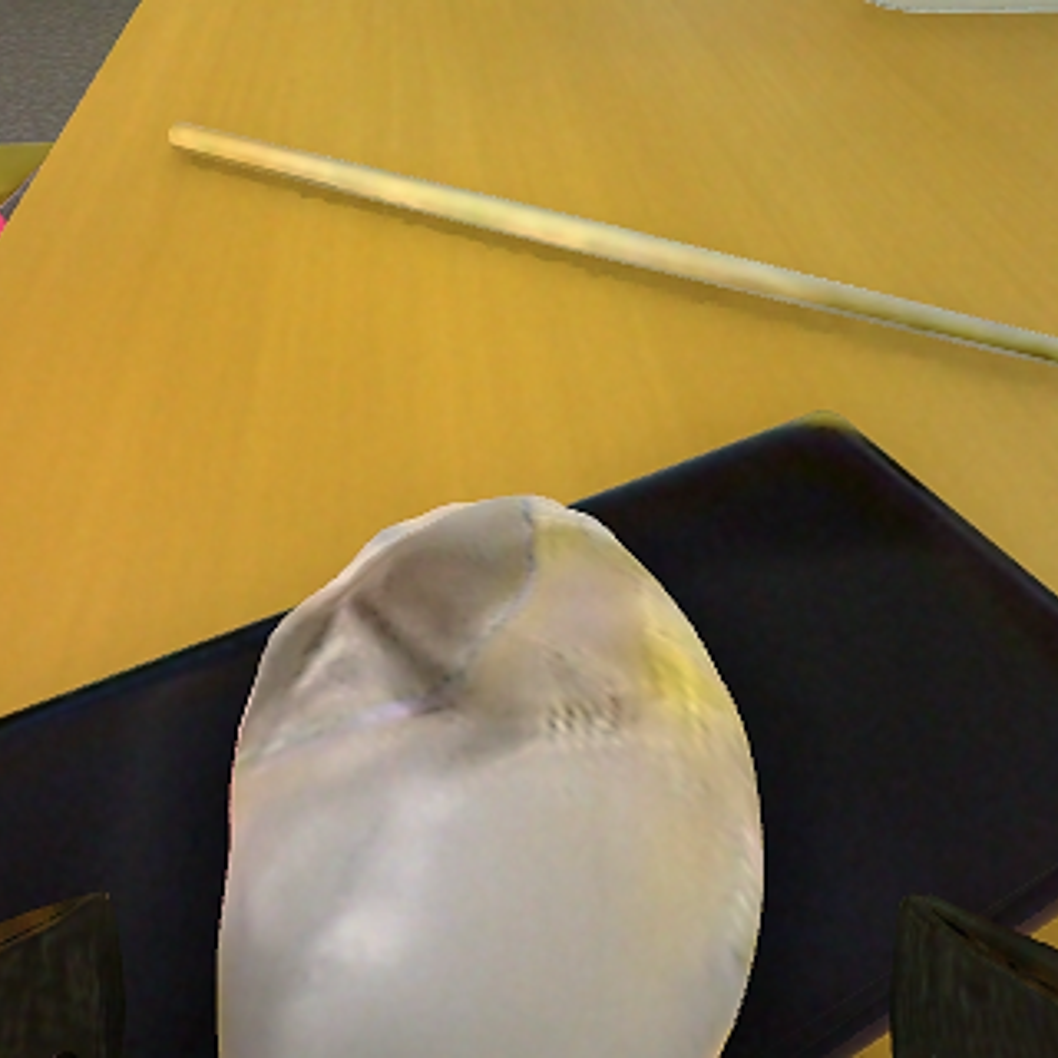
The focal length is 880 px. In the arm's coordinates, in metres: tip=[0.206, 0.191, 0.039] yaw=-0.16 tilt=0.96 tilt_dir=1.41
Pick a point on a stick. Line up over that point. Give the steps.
Stick: at (857, 302)
Spot straight below the gripper: (500, 1015)
Error right in the image ≈ 0.067 m
Error up in the image ≈ 0.129 m
Image right, in the arm's axes = (cos(yaw), sin(yaw)) = (cos(-0.16), sin(-0.16)) = (0.987, -0.159)
Image up, in the arm's axes = (-sin(yaw), cos(yaw)) = (0.159, 0.987)
Move = error right * image right + error up * image up = 0.067 * (0.987, -0.159) + 0.129 * (0.159, 0.987) = (0.087, 0.117) m
Target = tip + move = (0.206, 0.191) + (0.087, 0.117) = (0.293, 0.308) m
Distance to move = sqrt(0.087^2 + 0.117^2) = 0.146 m
Lined up already (within 0.02 m)? 0.146 >= 0.02, so no
